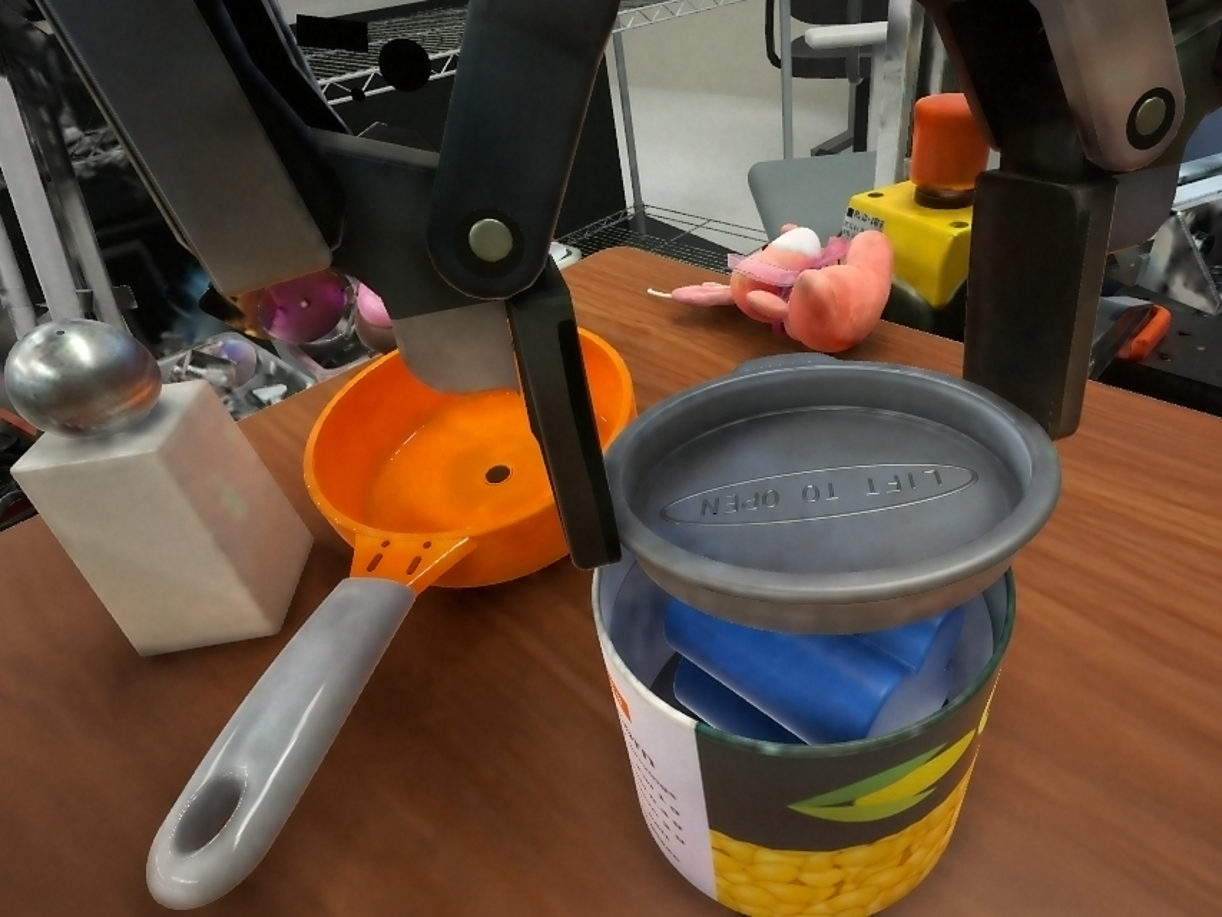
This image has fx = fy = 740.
Query: Which is closest to the camera between the orange pan and the pink bunny plush toy at (770, 284)?
(A) the orange pan (B) the pink bunny plush toy
Result: (A) the orange pan
Query: Distance, the grey lid at (864, 447) to the white block-shaped container at (172, 489)?
(A) 0.083 metres (B) 0.253 metres (C) 0.145 metres (D) 0.441 metres
Result: (C) 0.145 metres
Query: Longest side of the white block-shaped container — how long?
(A) 0.082 metres (B) 0.022 metres (C) 0.042 metres (D) 0.011 metres
Result: (A) 0.082 metres
Query: Who's farther from the camera here, the white block-shaped container or the grey lid at (864, 447)?
(A) the grey lid (B) the white block-shaped container
Result: (B) the white block-shaped container
